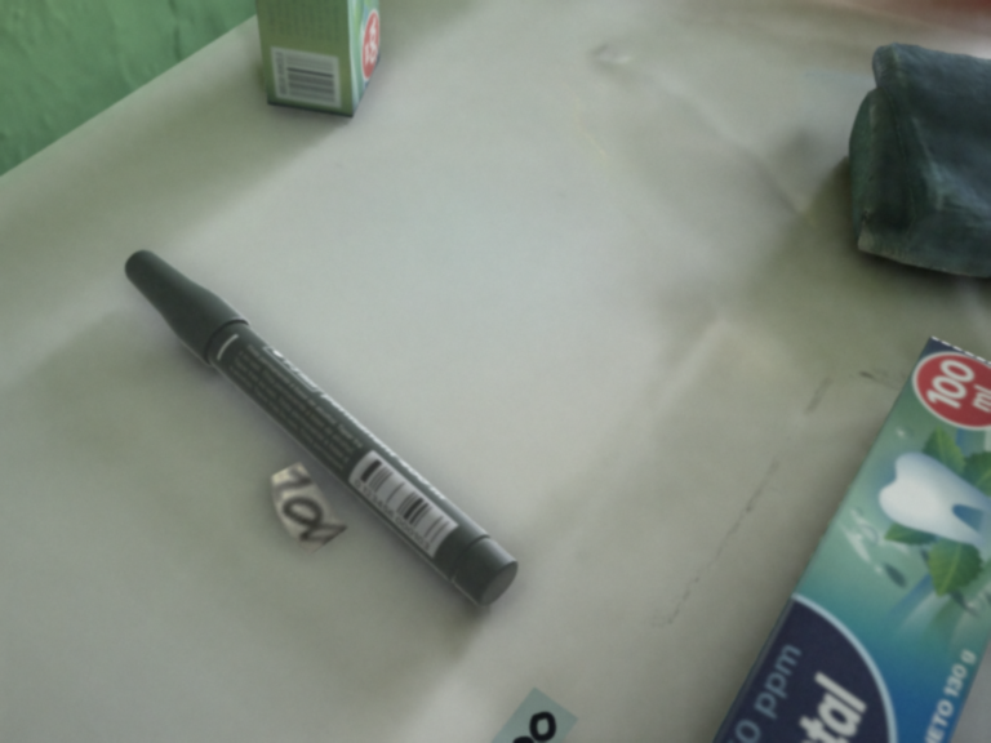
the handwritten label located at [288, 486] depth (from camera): 28 cm
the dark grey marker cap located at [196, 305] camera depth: 30 cm
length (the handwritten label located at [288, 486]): 2 cm
